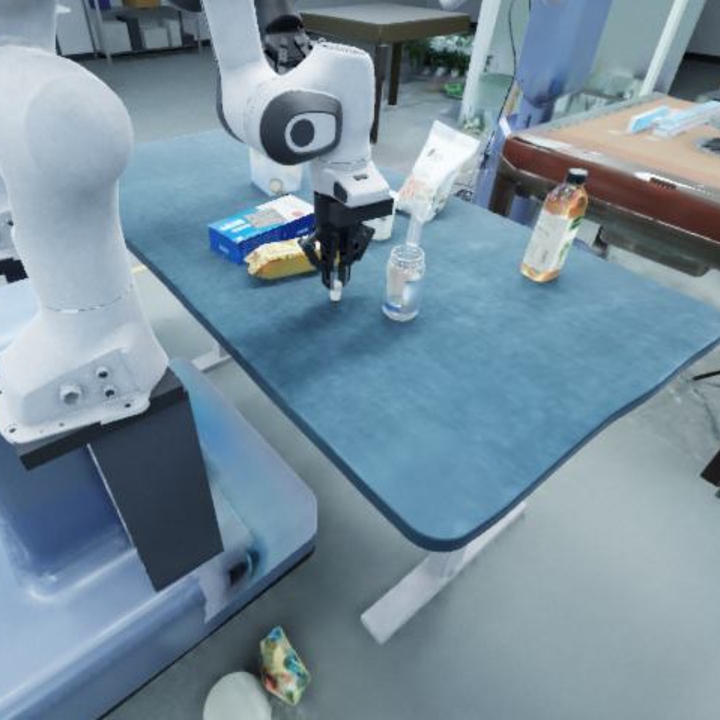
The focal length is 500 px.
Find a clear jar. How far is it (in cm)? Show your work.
Pixel: (399, 299)
Edges: (385, 280), (422, 285)
Span in the image = √((422 - 385)² + (285 - 280)²) = 37 px
Actual span ≈ 5.8 cm
Depth = focal length · actual span / span in the image = 500 · 5.8 / 37 = 78.4 cm
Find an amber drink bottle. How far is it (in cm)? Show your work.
Pixel: (555, 236)
Edges: (534, 279), (573, 185)
Span in the image = √((573 - 534)² + (279 - 185)²) = 102 px
Actual span ≈ 16.8 cm
Depth = focal length · actual span / span in the image = 500 · 16.8 / 102 = 82.4 cm
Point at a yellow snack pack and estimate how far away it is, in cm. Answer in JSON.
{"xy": [266, 266], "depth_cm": 88.8}
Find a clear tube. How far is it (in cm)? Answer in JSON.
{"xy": [418, 223], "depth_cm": 74.6}
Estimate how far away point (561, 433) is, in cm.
63.9
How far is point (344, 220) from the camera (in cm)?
68.8
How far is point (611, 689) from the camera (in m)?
1.074
